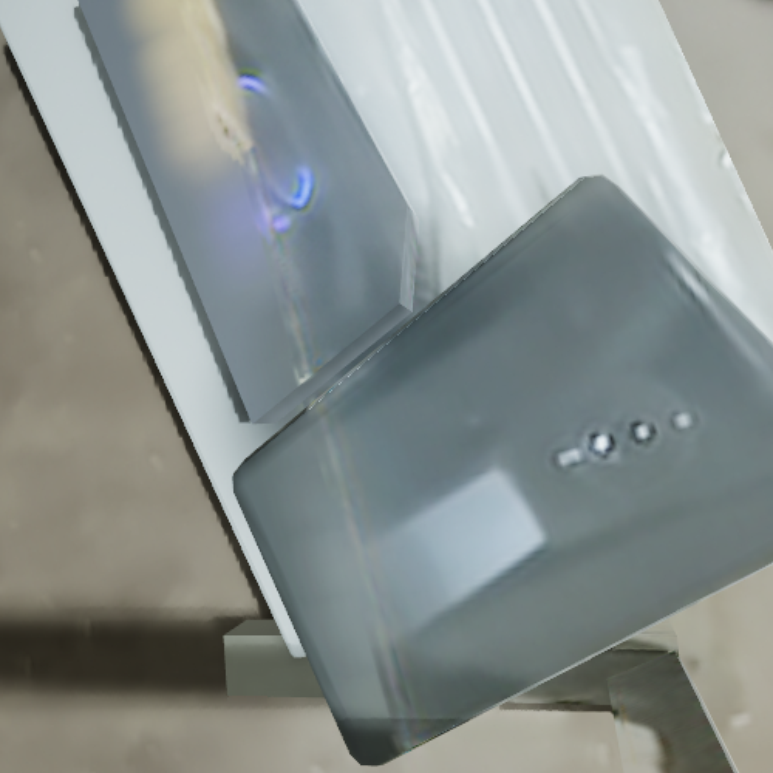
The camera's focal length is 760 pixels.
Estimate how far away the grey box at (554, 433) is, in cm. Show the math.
Actual size ≈ 18.9 cm
Edge pixels: (272, 579), (758, 328)
Apparent size = √((758 - 272)² + (579 - 328)²) = 547 px
Distance from the camera = focal length × actual size / apparent size = 760 × 18.9 / 547 = 26.3 cm
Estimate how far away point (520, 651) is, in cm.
25.8
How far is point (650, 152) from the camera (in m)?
0.324
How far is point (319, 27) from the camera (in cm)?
36.8
